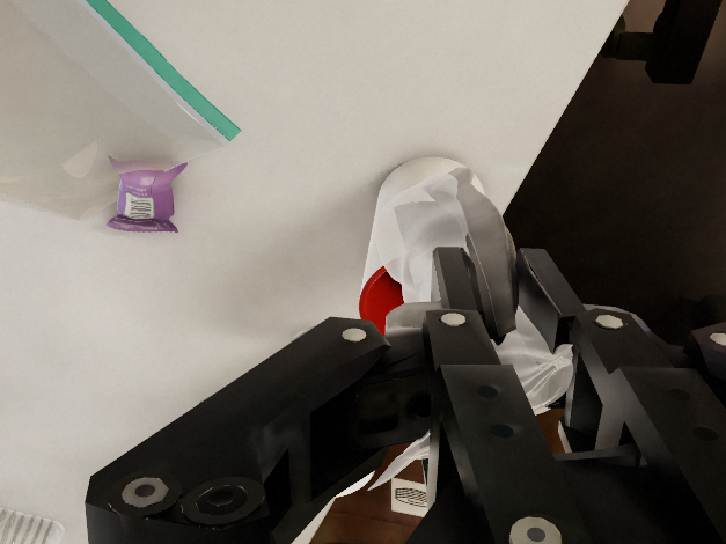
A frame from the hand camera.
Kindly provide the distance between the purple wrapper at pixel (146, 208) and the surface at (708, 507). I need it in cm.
44.9 centimetres.

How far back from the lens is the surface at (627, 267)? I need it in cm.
166.4 centimetres.

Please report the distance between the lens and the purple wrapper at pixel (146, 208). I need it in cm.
48.1 centimetres.

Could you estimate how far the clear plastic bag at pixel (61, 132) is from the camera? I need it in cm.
42.1 centimetres.

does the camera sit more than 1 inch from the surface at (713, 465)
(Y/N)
Y.

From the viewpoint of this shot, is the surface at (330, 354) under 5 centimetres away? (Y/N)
N.

